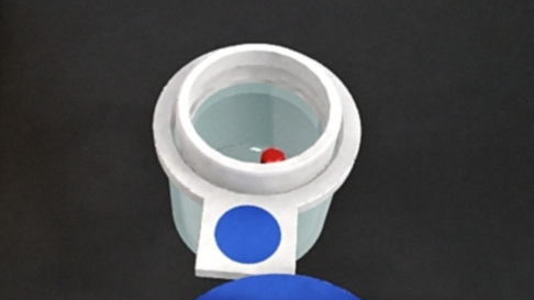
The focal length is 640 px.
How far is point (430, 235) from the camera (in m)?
0.228
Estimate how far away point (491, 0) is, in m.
0.282
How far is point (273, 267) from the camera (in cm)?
16.7
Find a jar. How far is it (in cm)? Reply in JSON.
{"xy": [296, 107], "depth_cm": 21.2}
